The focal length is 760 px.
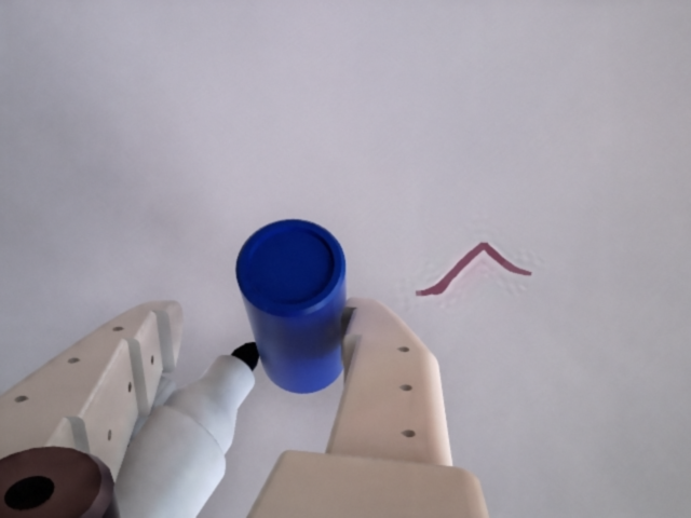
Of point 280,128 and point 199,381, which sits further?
point 280,128

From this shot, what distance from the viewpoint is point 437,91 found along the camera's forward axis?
21.2 cm

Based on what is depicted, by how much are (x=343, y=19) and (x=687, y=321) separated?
0.414 ft

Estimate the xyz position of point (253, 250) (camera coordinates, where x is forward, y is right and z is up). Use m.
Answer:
(0.115, -0.014, 0.001)

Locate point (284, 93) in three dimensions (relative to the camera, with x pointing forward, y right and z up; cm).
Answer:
(21.1, -1.7, 4.6)

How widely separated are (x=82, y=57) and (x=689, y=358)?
0.178 metres

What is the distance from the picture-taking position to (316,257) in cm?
11.5

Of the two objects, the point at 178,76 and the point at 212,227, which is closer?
the point at 212,227

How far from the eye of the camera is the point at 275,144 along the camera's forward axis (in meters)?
0.202

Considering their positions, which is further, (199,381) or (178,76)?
(178,76)

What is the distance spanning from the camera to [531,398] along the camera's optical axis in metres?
0.168

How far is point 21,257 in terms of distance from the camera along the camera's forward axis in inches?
7.29

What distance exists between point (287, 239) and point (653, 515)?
99mm

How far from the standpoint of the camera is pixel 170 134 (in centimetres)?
20.4

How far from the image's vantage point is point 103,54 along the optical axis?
0.218 metres

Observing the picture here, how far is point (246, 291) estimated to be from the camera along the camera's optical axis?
0.364 ft

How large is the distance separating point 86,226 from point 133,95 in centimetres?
4.3
